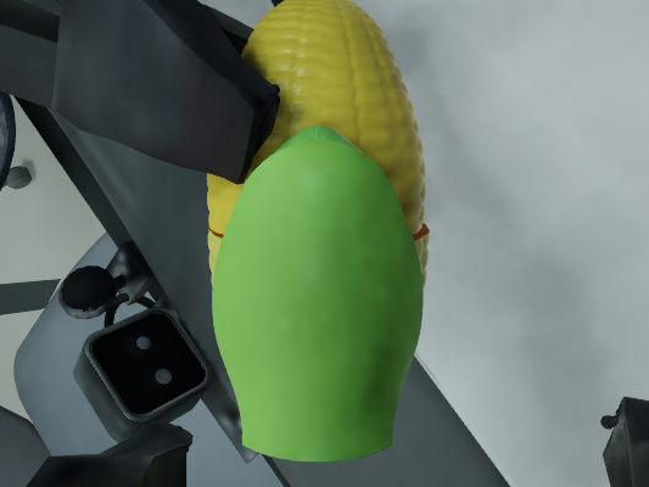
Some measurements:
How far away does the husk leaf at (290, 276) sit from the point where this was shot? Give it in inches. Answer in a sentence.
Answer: The distance between the lens and the husk leaf at (290, 276) is 4.1 inches.
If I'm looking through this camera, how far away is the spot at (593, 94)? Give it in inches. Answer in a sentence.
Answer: The camera is separated from the spot at (593, 94) by 7.7 inches.
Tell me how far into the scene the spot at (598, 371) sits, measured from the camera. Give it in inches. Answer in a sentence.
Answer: The distance from the camera to the spot at (598, 371) is 8.3 inches.
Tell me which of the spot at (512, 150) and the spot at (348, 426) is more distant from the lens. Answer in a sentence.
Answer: Of the pair the spot at (512, 150) and the spot at (348, 426), the one farther out is the spot at (512, 150).
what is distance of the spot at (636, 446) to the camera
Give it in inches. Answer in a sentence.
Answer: From where the picture was taken, the spot at (636, 446) is about 3.1 inches away.
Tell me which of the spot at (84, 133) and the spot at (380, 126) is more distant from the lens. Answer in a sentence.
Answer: As for the spot at (84, 133) and the spot at (380, 126), the farther away is the spot at (84, 133).
